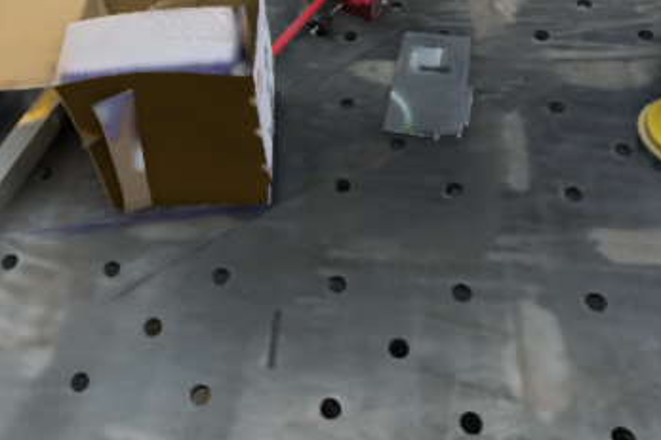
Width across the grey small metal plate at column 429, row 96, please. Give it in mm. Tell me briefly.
Roughly 77 millimeters.
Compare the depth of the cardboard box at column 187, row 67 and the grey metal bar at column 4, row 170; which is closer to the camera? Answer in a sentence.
The cardboard box is the nearer one.
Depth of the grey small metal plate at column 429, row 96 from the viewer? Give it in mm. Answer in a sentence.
It's about 651 millimeters away.
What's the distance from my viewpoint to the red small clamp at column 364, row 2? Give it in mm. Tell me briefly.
Roughly 715 millimeters.
